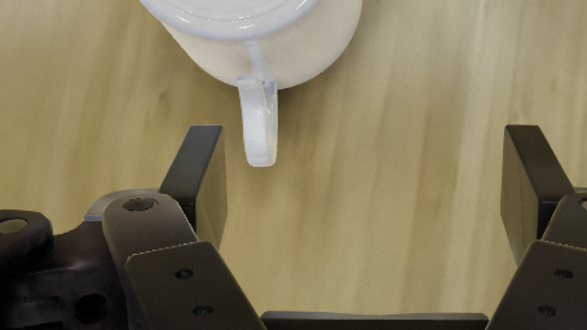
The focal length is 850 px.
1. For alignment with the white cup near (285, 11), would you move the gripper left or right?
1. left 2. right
1.
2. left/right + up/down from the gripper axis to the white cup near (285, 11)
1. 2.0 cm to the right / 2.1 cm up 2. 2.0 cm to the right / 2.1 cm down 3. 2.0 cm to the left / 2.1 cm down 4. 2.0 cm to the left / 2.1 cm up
4.
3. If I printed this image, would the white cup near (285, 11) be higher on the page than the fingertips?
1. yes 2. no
1.
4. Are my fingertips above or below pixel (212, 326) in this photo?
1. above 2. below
1.
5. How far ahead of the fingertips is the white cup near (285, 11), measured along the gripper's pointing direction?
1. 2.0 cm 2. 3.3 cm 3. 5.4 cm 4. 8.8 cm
3.
